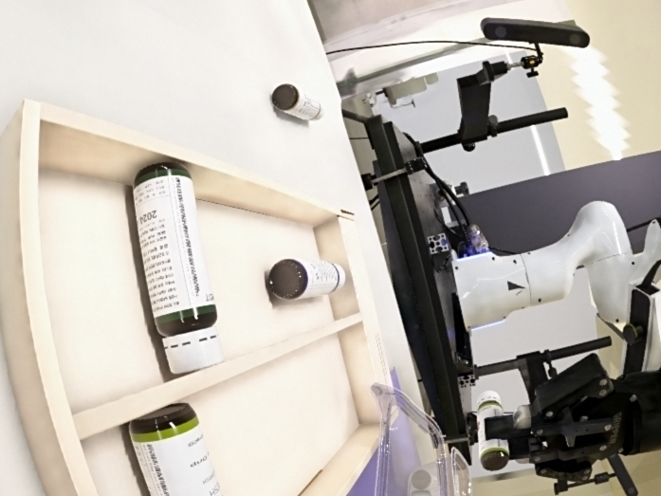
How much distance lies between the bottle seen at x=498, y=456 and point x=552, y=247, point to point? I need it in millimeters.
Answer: About 564 mm.
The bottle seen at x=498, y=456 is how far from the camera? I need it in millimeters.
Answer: About 247 mm.
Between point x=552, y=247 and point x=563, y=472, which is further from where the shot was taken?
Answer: Point x=552, y=247.
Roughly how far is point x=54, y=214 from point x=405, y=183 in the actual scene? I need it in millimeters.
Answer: About 555 mm.
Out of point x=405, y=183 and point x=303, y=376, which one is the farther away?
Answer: Point x=405, y=183.
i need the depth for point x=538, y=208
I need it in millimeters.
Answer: About 1817 mm.
